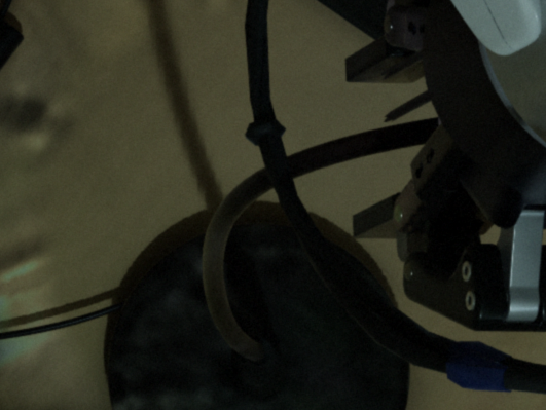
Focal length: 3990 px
**Question:** distance from camera to the spot at (541,271)?
**Answer:** It's 109cm away.

**Question:** What's the depth of the black gooseneck desk lamp at (252,375) in this frame?
**Answer:** The camera is 153cm from the black gooseneck desk lamp at (252,375).

**Question:** Estimate the real-world distance between the spot at (541,271) and the spot at (329,189).
**Answer:** The distance is about 52cm.

**Question:** I need the actual distance from the black gooseneck desk lamp at (252,375) to the spot at (347,337), not the on-screen one.
**Answer:** Best guess: 6cm.

**Question:** For my depth test, please say which of the spot at (168,325) and the spot at (447,128) is the farther object.
**Answer:** The spot at (168,325) lies farther out.

